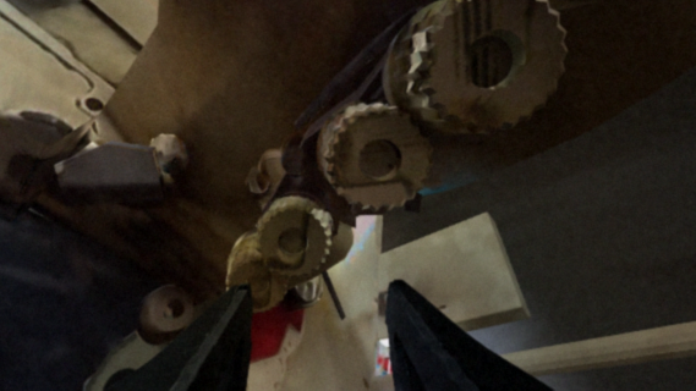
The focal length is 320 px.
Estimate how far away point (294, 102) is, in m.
0.140
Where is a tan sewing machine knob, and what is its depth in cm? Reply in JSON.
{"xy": [294, 221], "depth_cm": 10.7}
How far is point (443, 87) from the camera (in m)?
0.057
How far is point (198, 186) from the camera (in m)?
0.187
